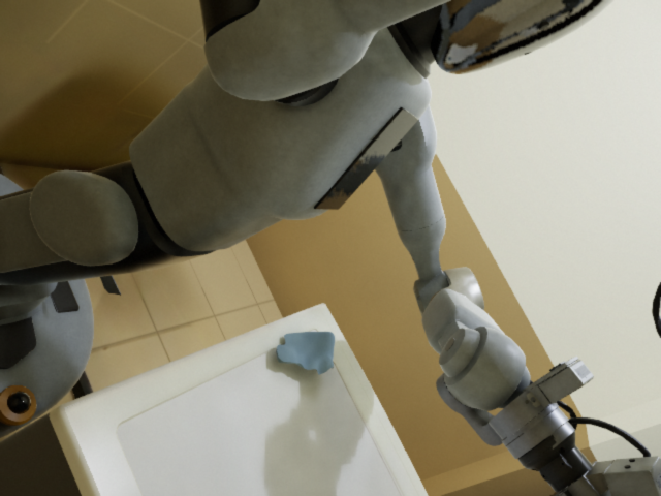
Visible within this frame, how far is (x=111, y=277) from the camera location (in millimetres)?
1043

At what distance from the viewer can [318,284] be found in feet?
7.282

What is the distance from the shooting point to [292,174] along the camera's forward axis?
59.1cm

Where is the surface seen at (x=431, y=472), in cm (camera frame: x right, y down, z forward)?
(39.9, 89.0, 206.1)

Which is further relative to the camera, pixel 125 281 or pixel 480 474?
pixel 480 474

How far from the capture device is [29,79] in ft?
3.972

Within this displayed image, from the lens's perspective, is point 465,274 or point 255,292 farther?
point 255,292

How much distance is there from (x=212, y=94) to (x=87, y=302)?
30.33 inches

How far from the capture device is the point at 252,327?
6.792ft

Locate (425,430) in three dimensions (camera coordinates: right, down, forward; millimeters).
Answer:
(375, 723, 2063)

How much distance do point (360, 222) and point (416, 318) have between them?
0.446m

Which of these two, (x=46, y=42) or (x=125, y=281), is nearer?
(x=46, y=42)

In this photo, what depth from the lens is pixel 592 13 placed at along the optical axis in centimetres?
53.9

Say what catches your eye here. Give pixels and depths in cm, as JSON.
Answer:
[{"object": "cloth", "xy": [306, 350], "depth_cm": 69.4}]

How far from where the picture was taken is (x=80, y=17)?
1.117 metres

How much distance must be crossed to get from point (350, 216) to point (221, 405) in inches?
64.64

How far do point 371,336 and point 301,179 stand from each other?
161.1 centimetres

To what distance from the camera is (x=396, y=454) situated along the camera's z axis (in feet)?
2.655
